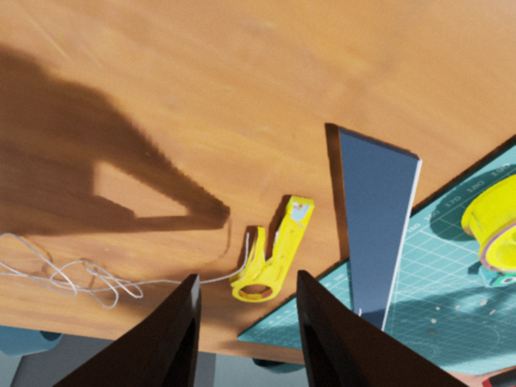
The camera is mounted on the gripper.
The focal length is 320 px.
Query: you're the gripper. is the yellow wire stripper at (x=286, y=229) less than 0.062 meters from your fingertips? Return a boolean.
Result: true
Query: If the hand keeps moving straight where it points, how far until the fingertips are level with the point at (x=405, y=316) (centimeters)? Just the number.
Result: 6.6
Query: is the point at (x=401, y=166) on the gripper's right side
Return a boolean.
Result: true
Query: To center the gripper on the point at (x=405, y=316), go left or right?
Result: right
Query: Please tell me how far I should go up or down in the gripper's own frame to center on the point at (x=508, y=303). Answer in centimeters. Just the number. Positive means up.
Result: -7.7
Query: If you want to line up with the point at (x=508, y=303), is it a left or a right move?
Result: right
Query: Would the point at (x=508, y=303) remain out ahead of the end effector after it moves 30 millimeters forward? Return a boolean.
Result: true
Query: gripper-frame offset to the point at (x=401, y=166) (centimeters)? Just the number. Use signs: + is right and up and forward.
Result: 5.4, 4.1, 1.2
